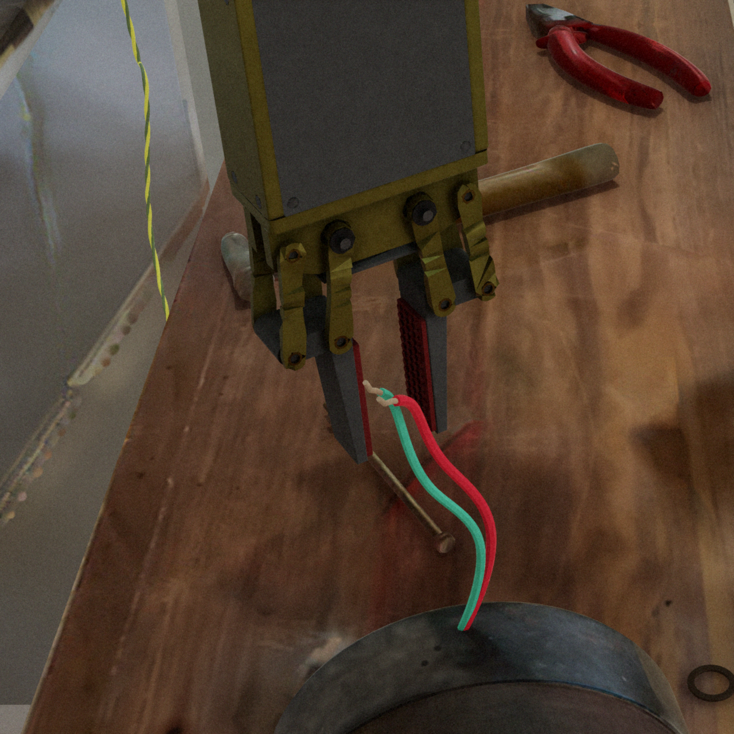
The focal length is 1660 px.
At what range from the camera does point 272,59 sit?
0.566 meters

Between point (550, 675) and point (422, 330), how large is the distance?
0.782 feet

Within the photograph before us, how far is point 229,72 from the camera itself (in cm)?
58.0

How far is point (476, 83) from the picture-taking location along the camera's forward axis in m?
0.608

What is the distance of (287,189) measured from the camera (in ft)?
1.948

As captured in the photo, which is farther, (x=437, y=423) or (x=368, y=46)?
(x=437, y=423)

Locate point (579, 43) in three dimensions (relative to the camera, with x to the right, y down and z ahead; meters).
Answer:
(0.138, -0.209, 1.073)

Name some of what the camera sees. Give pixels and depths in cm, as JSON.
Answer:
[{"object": "hammer", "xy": [528, 182], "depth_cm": 90.3}, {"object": "small washer ring", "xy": [725, 694], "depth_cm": 60.3}, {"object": "dark grey cylinder", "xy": [477, 653], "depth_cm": 45.6}, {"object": "long brass bolt", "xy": [445, 544], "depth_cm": 68.2}, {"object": "red handled pliers", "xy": [563, 49], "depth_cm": 104.4}]

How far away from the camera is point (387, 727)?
445 mm

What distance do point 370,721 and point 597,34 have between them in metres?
0.710

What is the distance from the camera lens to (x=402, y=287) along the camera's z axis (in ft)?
2.215

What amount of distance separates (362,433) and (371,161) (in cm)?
12.5

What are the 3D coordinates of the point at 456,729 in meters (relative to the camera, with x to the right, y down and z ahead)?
(0.024, 0.095, 0.436)

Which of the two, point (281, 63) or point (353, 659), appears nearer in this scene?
point (353, 659)

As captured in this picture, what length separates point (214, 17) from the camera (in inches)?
22.64

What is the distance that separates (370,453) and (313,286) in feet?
0.249

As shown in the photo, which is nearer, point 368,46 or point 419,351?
point 368,46

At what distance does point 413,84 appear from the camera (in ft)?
1.956
